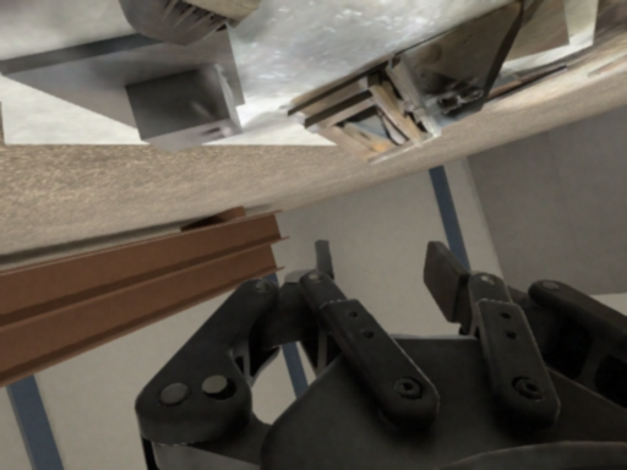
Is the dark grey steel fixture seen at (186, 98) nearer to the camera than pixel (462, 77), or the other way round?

the dark grey steel fixture seen at (186, 98)

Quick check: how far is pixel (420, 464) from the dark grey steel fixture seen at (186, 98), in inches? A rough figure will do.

18 inches

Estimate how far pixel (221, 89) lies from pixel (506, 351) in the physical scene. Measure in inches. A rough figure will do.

17 inches

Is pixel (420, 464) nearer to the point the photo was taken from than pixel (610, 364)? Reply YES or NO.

YES

